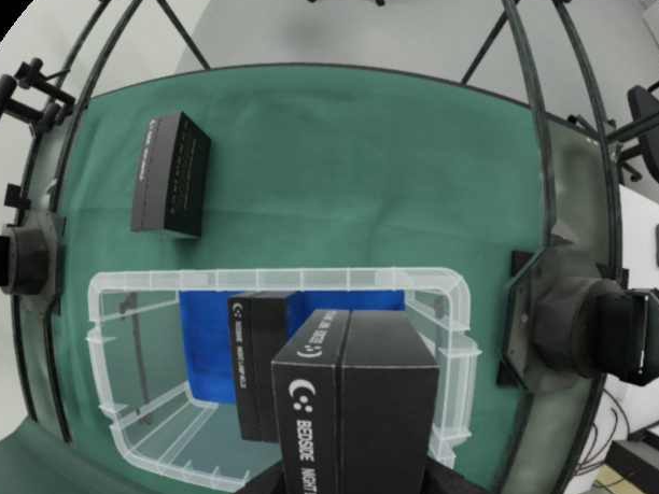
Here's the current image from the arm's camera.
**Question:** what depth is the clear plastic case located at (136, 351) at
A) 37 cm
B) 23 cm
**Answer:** B

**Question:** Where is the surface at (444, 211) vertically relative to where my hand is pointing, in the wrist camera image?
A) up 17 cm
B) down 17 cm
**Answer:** A

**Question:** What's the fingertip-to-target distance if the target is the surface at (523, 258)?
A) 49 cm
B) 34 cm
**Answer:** B

